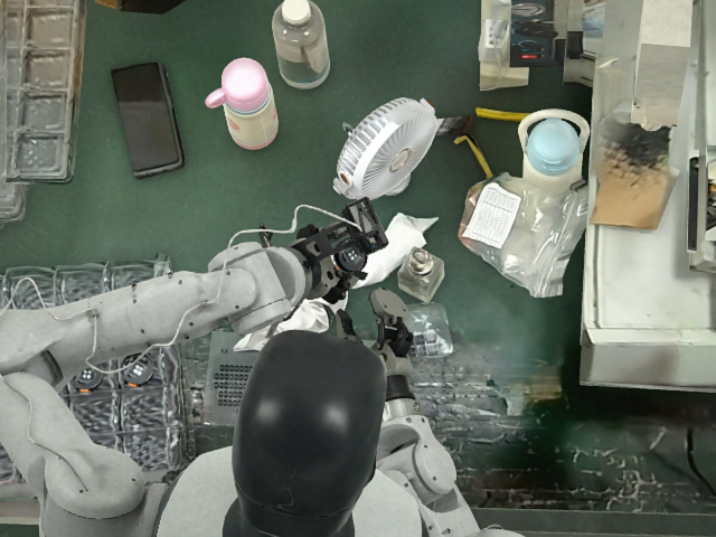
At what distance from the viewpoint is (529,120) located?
4407mm

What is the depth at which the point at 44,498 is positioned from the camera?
3991 millimetres

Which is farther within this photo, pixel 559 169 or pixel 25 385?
pixel 559 169

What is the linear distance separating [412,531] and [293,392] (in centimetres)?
34.9

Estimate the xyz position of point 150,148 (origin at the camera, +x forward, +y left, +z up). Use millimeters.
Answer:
(4611, 288, 167)

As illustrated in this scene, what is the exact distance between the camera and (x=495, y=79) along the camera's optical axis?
460.2 cm

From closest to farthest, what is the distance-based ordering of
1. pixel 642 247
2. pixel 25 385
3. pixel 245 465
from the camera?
pixel 245 465 < pixel 25 385 < pixel 642 247

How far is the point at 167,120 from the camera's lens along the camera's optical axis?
462.2 centimetres

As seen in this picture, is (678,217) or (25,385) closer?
(25,385)

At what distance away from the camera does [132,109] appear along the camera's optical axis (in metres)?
4.629

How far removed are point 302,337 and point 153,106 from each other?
3.377 feet

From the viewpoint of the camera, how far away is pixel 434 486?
4163 mm

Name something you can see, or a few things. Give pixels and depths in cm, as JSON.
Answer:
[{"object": "labelled plastic bag", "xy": [511, 232], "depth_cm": 451.6}, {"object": "white desk fan", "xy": [393, 158], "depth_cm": 443.6}, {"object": "pink capped flask", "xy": [248, 134], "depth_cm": 454.8}, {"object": "black phone", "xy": [139, 86], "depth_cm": 463.8}, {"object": "stained cardboard scrap", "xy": [627, 192], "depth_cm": 441.4}, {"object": "compartment tray", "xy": [38, 47], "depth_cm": 452.2}]

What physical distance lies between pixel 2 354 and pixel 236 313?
0.954 feet

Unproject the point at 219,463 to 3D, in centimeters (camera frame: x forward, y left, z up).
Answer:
(389.0, 16.2, -22.8)

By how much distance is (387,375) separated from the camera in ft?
13.889

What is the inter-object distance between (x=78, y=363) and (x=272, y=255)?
0.275 metres

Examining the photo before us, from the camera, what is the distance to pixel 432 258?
175.98 inches
